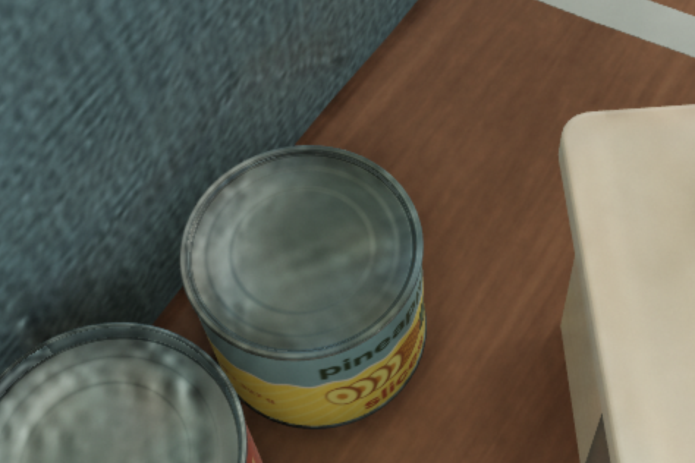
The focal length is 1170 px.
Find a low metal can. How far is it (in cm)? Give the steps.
Position in the image: (267, 230)
Opposite edges: (297, 145), (308, 429)
Size in pixels = √((308 − 297)² + (429 − 145)²) = 284 px
True size ≈ 8.1 cm
Depth = focal length × true size ÷ size in pixels = 1170 × 8.1 ÷ 284 = 33.4 cm
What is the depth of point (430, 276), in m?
0.363
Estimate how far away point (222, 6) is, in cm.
31.0
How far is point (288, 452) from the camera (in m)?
0.336
